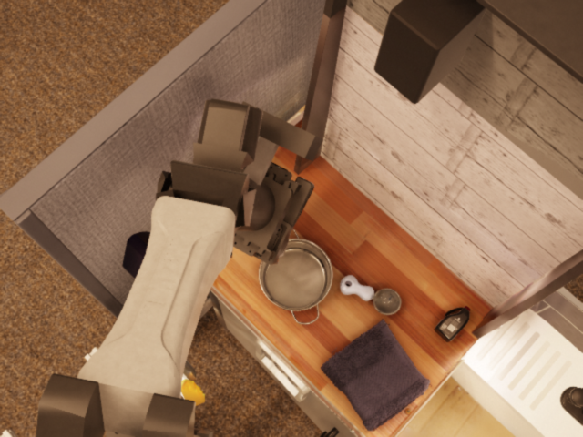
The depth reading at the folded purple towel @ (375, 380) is 869 millimeters.
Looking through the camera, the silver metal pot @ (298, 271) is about 919 millimeters away.
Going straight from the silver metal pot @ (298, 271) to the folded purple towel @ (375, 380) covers 172 millimeters.
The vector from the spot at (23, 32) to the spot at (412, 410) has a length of 1277 millimeters.
